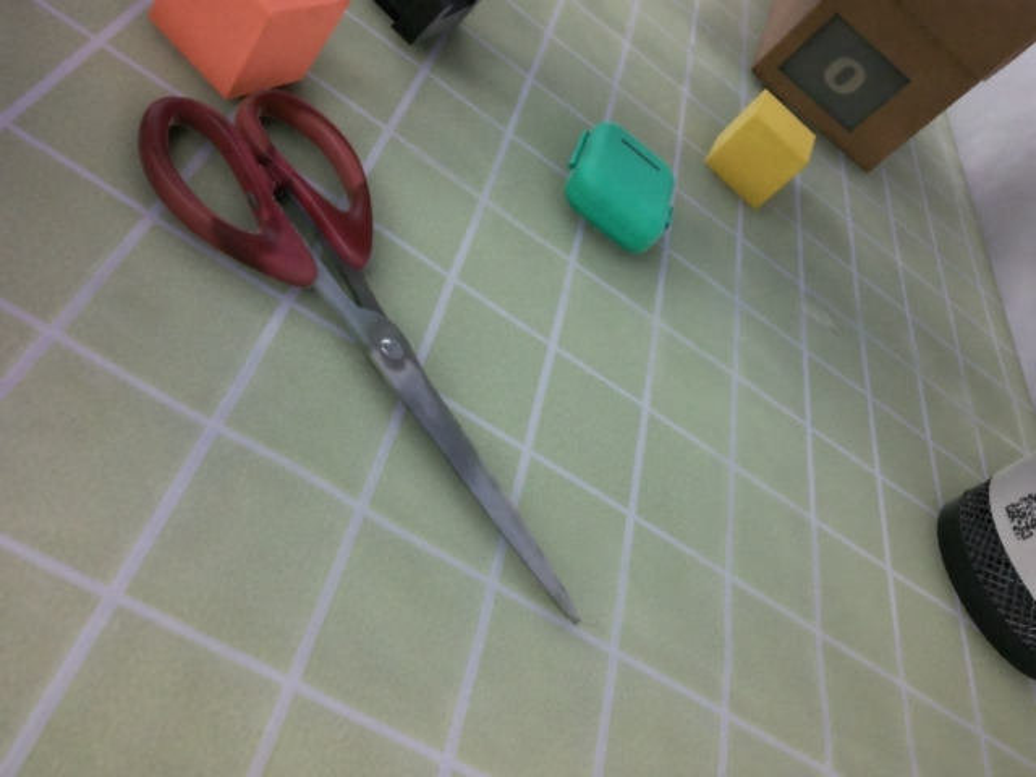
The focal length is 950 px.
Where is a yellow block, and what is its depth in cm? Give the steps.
Pixel: (766, 130)
Edges: (728, 184), (796, 116)
Size in pixels = sqrt((796 - 728)^2 + (184 - 116)^2) = 96 px
True size: about 4.7 cm
Depth = focal length * true size / size in pixels = 950 * 4.7 / 96 = 46.5 cm
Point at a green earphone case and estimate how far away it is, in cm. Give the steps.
Pixel: (641, 208)
Edges: (574, 150), (669, 226)
Size in pixels = sqrt((669 - 574)^2 + (226 - 150)^2) = 122 px
True size: about 4.7 cm
Depth = focal length * true size / size in pixels = 950 * 4.7 / 122 = 36.6 cm
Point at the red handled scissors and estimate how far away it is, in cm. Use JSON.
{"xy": [399, 360], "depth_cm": 25.5}
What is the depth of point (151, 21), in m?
0.280
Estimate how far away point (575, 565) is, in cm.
25.9
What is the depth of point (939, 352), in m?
0.493
